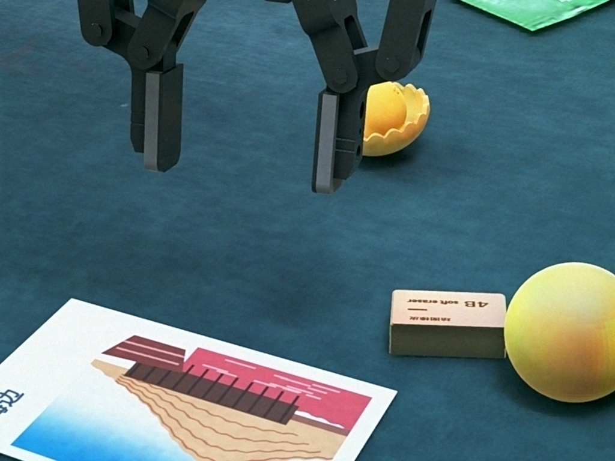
- closest to lens, pixel (242,27) or the rectangular block at (427,319): The rectangular block at (427,319).
- closest to lens, pixel (505,139) or pixel (425,325): Pixel (425,325).
- closest to lens, pixel (441,233) or pixel (268,56): Pixel (441,233).
- pixel (12,119) camera depth: 842 millimetres.
